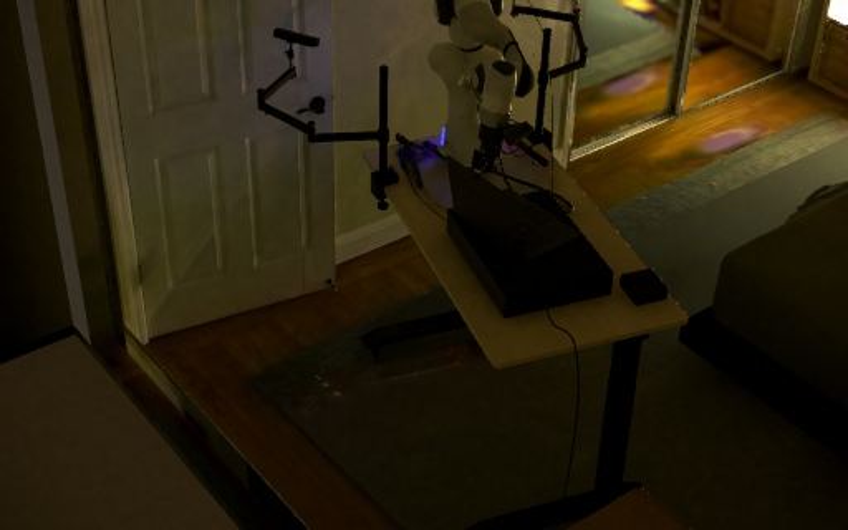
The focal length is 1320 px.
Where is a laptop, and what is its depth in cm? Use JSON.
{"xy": [529, 237], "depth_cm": 408.2}
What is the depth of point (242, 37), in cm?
463.2
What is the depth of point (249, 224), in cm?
508.9
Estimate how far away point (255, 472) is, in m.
4.450
